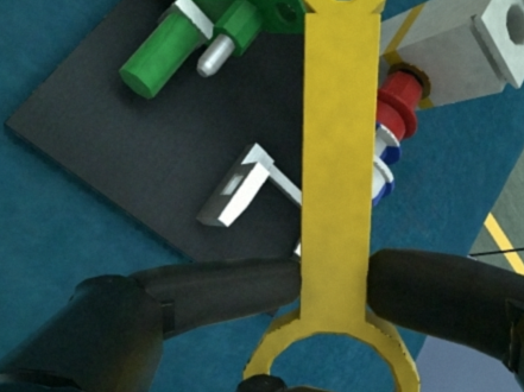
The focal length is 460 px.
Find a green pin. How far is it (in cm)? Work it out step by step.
Location: (161, 46)
Edges: (132, 89), (188, 21)
Span in the image = √((188 − 132)² + (89 − 21)²) = 88 px
Actual span ≈ 3.9 cm
Distance = focal length × actual span / span in the image = 460 × 3.9 / 88 = 20.4 cm
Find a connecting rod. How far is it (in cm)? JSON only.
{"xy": [329, 229], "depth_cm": 10.6}
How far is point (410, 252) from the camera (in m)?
0.10
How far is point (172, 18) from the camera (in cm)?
20.4
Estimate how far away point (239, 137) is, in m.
0.25
